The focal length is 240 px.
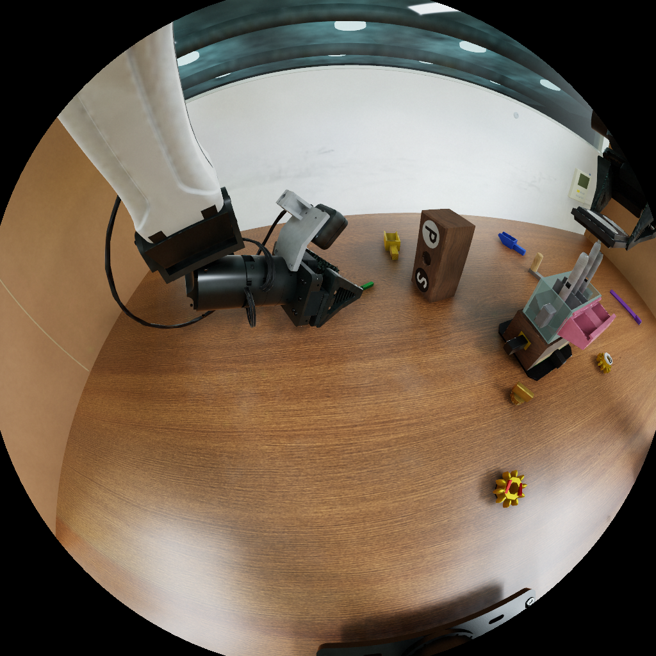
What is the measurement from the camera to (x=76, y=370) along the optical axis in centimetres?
26.6

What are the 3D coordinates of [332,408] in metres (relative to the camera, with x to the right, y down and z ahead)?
(0.004, 0.087, 0.245)

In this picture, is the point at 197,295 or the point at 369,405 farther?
the point at 369,405

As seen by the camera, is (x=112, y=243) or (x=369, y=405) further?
(x=112, y=243)

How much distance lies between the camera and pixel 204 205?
0.120 metres

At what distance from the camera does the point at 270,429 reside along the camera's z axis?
234mm

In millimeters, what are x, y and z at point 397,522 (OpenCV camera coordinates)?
(64, 179, 159)

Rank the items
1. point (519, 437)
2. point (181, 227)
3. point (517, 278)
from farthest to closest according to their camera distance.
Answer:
1. point (517, 278)
2. point (519, 437)
3. point (181, 227)

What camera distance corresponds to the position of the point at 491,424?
20.6 centimetres

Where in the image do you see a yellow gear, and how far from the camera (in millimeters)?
(503, 489), 143 millimeters

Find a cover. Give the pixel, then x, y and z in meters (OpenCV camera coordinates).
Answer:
(455,234), at (0.156, -0.115, 0.247)

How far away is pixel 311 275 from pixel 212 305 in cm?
10.1

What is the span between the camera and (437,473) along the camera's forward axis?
0.185 meters

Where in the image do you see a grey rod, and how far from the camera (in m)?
[583, 258], 0.136 m

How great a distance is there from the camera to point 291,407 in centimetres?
25.0

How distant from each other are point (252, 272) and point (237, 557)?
0.288 m

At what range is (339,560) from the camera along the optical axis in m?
0.139

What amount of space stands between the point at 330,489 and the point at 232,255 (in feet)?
0.815

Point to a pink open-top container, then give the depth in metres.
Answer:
(571, 325), 0.160 metres

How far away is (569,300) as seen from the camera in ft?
0.602

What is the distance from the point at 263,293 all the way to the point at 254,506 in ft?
0.712
